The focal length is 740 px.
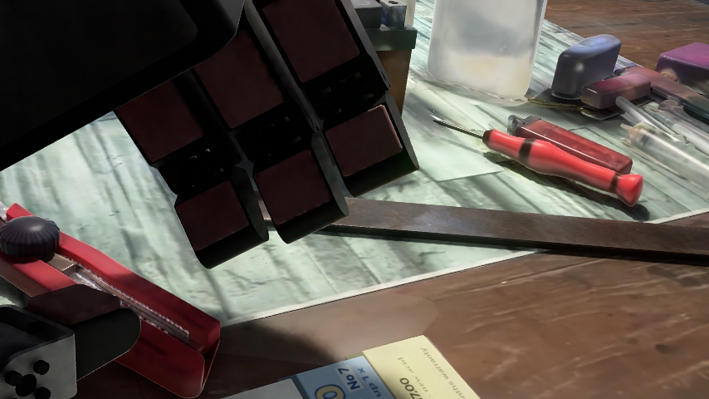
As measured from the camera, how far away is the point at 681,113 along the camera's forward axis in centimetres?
51.8

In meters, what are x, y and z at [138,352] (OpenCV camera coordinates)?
(-0.075, 0.053, 0.259)

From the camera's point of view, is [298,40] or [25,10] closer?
[25,10]

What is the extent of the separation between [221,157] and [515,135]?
0.758ft

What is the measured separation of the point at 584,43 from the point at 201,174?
38.0 cm

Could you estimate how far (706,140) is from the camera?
46.9 centimetres

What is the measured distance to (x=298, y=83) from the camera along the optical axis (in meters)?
0.268

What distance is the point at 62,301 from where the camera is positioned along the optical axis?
0.230 metres

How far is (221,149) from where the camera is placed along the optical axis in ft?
0.937

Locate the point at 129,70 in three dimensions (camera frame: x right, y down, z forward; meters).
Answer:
(-0.029, -0.016, 0.095)

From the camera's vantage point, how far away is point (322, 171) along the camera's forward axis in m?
0.273

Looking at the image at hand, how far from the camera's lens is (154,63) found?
0.310 ft

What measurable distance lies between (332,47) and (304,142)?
3.9cm

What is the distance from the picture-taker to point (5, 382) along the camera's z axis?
19.8 centimetres

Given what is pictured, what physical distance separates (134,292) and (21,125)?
0.201m

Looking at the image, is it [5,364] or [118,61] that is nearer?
[118,61]

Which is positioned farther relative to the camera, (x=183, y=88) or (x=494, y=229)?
(x=494, y=229)

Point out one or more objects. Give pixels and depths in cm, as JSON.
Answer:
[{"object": "dark flat metal bar", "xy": [657, 239], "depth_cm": 37.4}, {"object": "blue-grey rounded block", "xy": [602, 56], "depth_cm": 56.1}, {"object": "red screwdriver", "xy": [528, 151], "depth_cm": 42.4}, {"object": "clear syringe", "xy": [657, 142], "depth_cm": 45.7}]
